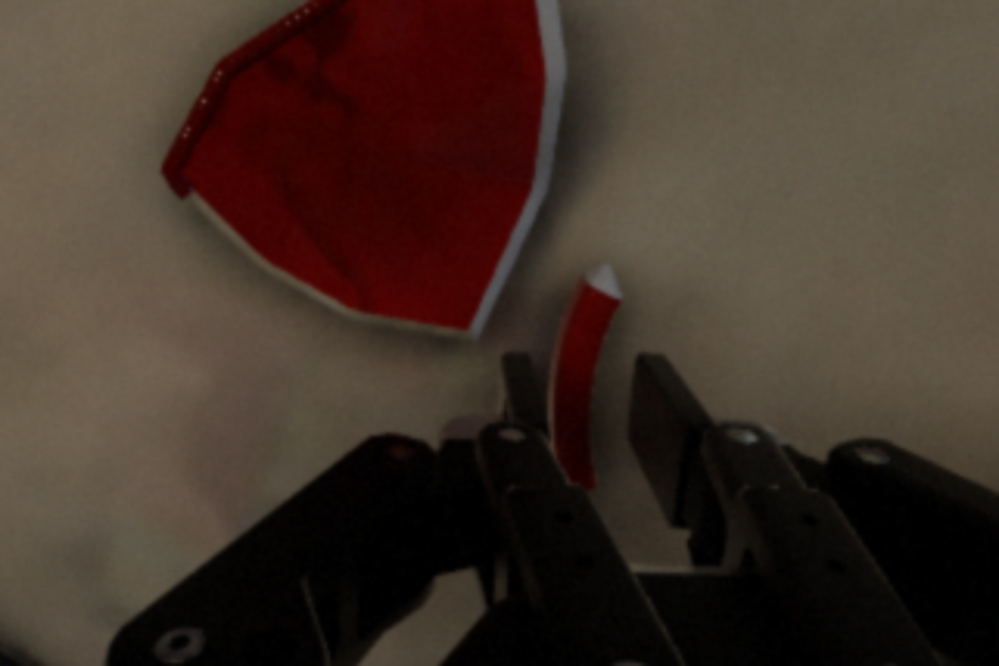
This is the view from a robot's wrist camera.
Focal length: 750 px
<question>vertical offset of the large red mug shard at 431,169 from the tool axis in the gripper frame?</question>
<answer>49 mm up</answer>
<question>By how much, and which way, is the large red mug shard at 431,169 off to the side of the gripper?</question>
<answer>33 mm left</answer>
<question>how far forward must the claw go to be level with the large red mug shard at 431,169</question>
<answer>About 8 mm</answer>
